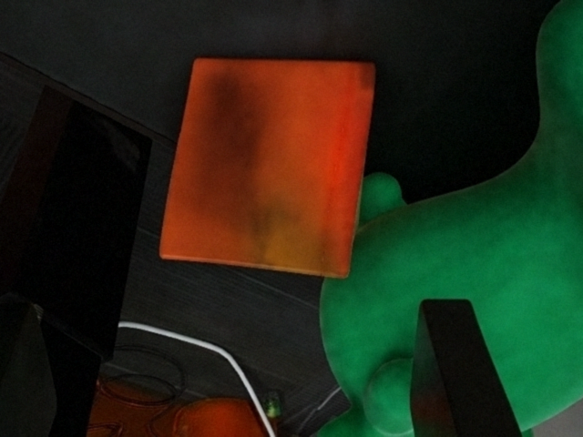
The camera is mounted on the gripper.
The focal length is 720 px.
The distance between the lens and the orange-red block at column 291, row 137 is six inches.
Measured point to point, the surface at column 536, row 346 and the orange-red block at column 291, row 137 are three inches apart.
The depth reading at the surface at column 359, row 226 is seven inches.
